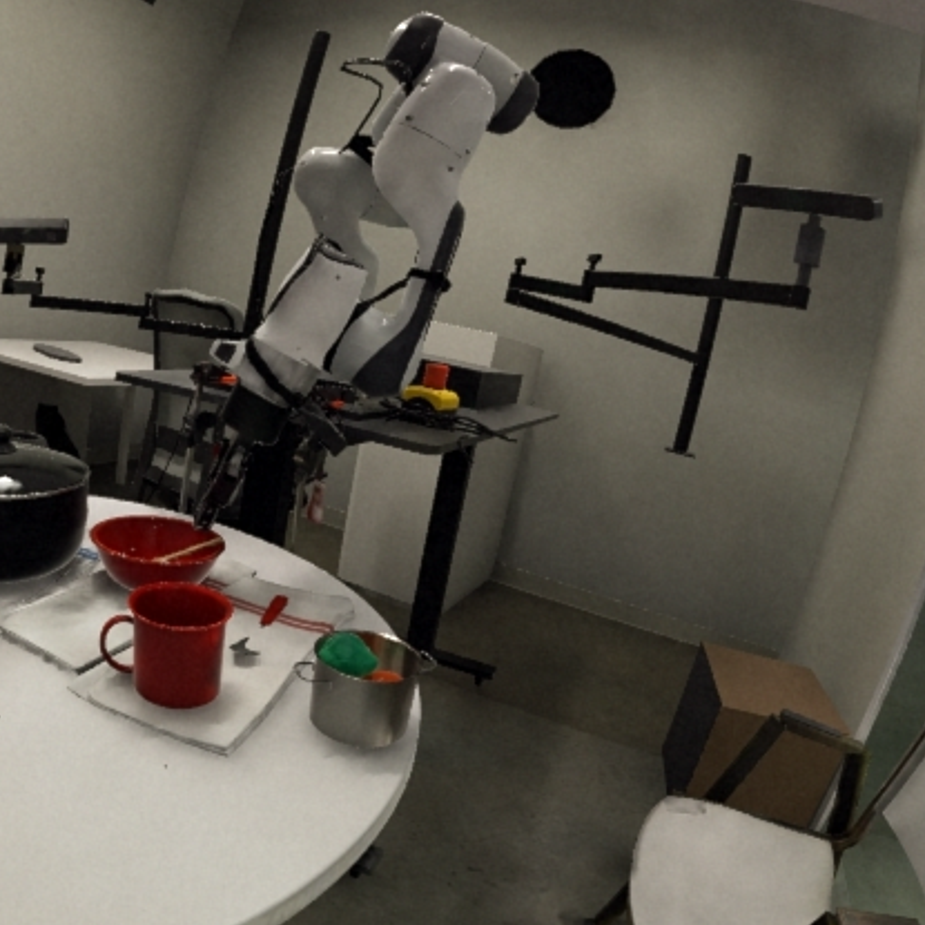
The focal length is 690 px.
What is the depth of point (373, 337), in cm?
76.8
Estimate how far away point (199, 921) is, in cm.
32.2
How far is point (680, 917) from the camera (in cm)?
80.9
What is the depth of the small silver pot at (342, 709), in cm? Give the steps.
Physical size ≈ 9.5 cm
Edge pixels: (306, 662), (409, 710)
Size in pixels = √((409 - 306)² + (710 - 662)²) = 114 px
Depth = focal length × physical size / size in pixels = 690 × 9.5 / 114 = 57.5 cm
